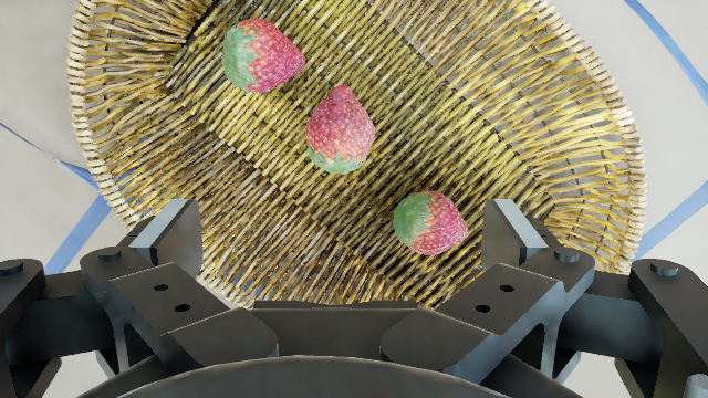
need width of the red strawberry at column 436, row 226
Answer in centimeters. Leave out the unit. 3.1
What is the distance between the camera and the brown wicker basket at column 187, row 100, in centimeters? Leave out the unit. 27.9
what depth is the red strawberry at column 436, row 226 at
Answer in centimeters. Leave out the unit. 27.2
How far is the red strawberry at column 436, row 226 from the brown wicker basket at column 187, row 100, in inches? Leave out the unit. 5.3
